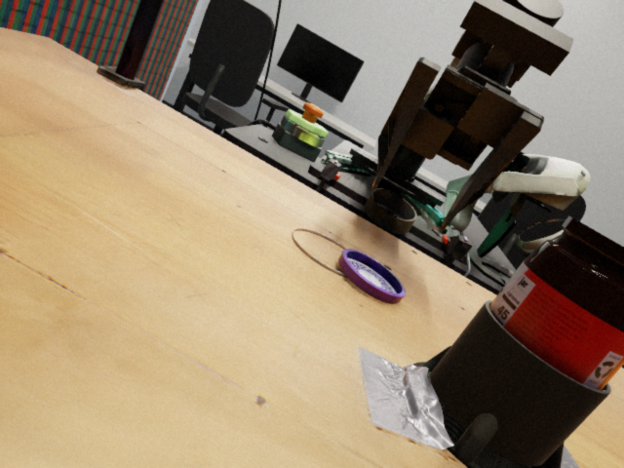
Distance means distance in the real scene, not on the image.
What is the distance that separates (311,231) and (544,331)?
0.846 feet

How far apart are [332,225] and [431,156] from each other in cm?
12.7

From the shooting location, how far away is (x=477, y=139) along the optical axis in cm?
47.7

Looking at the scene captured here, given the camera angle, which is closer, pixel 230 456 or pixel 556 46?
pixel 230 456

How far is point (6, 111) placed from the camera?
360 millimetres

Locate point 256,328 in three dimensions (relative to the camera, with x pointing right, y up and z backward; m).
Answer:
(-0.031, -0.052, -0.271)

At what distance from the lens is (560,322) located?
24.8cm

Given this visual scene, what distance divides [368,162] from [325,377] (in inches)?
27.30

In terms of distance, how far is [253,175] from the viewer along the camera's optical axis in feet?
1.823

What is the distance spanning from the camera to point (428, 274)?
1.842ft

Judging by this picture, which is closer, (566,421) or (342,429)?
(342,429)

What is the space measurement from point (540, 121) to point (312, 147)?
1.715 ft

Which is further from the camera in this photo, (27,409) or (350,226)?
(350,226)

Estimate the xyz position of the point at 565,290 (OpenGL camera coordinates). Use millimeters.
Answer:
(129, -28, -248)

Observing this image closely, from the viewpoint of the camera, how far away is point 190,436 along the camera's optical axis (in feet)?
0.595

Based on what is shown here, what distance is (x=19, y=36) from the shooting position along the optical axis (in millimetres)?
571

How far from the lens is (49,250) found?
23.8 cm
